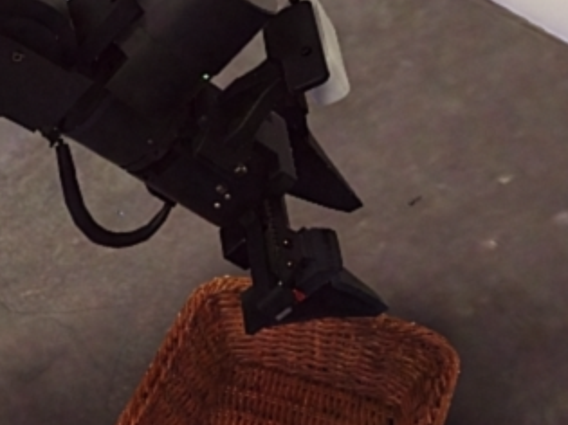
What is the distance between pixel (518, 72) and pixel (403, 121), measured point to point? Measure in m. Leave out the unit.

0.137

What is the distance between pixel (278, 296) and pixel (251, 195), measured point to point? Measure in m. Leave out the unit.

0.060

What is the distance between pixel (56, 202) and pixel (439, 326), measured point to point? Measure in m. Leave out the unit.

0.349

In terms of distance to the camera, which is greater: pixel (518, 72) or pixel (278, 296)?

pixel (518, 72)

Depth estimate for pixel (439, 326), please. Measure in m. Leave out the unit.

0.876

